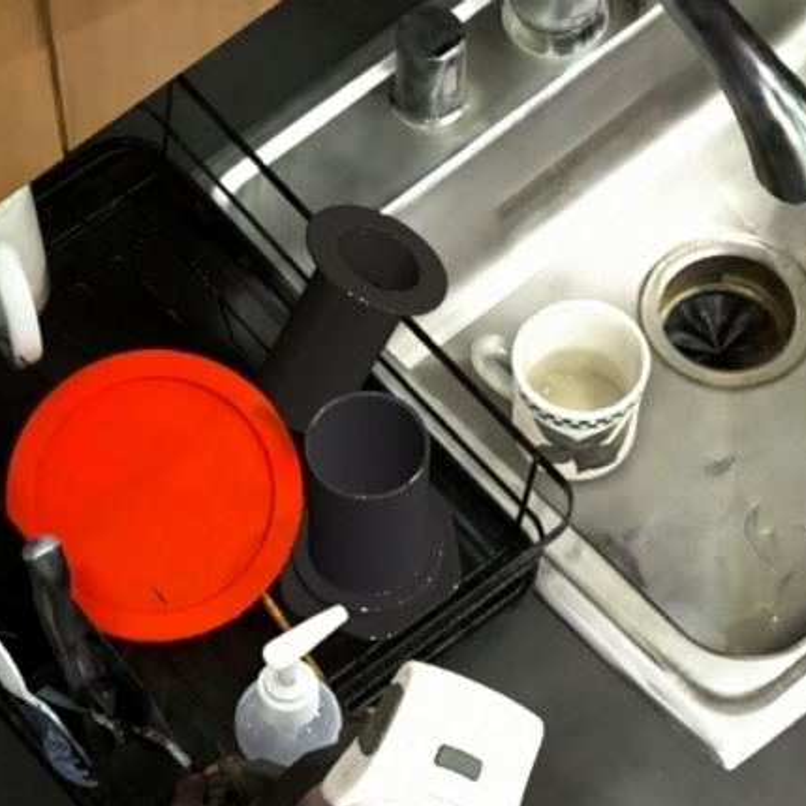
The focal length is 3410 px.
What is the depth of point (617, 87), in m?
2.119
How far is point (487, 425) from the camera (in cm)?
208.6
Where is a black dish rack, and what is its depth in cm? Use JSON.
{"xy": [378, 664], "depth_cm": 173.4}
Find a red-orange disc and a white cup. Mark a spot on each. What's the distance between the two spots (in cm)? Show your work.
Red-orange disc: at (188, 511), depth ≈ 182.2 cm
White cup: at (568, 397), depth ≈ 208.8 cm
Gap in the image plane ≈ 21.5 cm
Depth gap = 208.8 − 182.2 = 26.6 cm
Distance = √(gap in the image plane² + depth gap²) = √(21.5² + 26.6²) = 34.2 cm
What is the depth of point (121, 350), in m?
1.934
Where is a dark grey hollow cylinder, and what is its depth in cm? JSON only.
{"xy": [386, 577], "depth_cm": 180.0}
